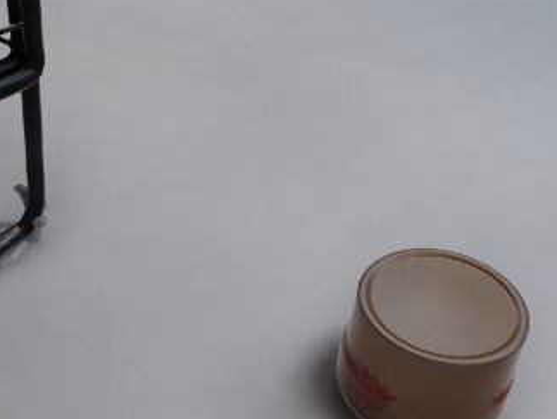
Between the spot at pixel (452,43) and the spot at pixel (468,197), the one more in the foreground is the spot at pixel (468,197).
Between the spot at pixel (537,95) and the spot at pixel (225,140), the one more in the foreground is the spot at pixel (225,140).
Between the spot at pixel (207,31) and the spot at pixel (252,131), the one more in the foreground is the spot at pixel (252,131).
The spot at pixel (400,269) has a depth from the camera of 16 cm.
